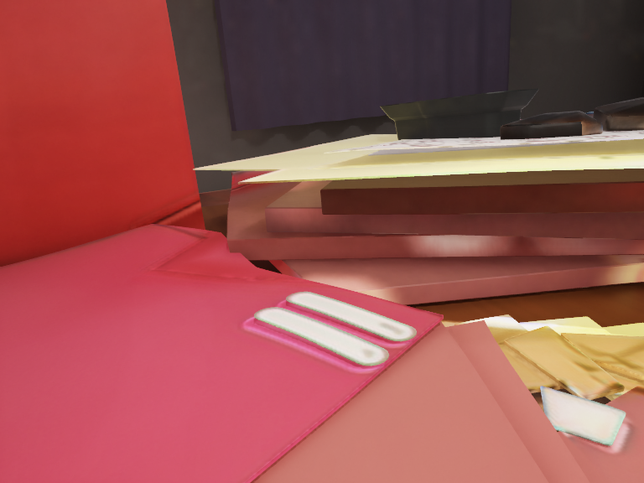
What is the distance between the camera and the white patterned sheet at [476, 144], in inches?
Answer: 8.6 inches.
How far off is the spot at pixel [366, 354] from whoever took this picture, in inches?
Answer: 6.4 inches.
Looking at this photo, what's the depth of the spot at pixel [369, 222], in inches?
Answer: 10.5 inches.
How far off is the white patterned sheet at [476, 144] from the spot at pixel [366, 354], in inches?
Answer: 4.5 inches.
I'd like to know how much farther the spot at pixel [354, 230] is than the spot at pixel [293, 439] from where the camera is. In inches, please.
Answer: 5.6 inches.
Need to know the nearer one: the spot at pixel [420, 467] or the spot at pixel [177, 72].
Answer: The spot at pixel [420, 467].
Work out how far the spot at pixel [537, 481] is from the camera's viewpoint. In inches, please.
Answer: 3.5 inches.
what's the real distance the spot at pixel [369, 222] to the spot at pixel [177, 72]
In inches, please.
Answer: 7.7 inches.
